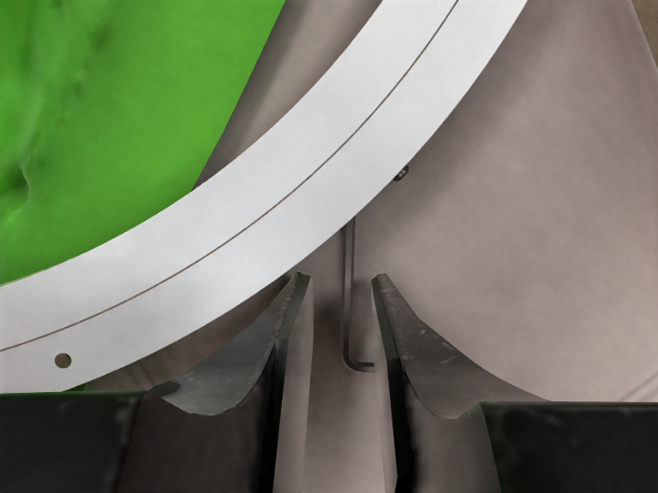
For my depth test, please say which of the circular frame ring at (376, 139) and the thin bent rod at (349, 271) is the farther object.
The thin bent rod
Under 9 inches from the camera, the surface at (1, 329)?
Yep
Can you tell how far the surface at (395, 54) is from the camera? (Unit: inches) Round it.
5 inches
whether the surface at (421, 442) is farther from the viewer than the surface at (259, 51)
Nope
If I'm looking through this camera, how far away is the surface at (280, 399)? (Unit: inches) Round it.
4 inches
